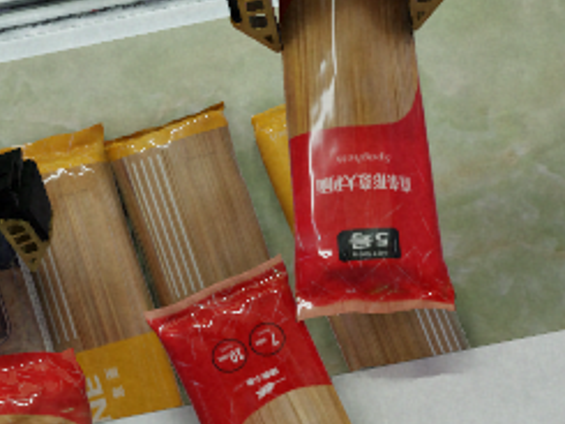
deeper object, the red spaghetti bag at [222, 351] vs the pasta bag at [194, 252]	pasta bag
pixel [328, 24] depth from viewpoint (metres)	2.2
pixel [377, 236] distance from lens (metres)	2.2
distance from the red spaghetti bag at [222, 351] to the pasta bag at [194, 252] (metres)	0.4
depth of pixel [545, 392] (metres)	2.2
closer to camera (pixel [559, 192] vs pixel [268, 404])	pixel [268, 404]
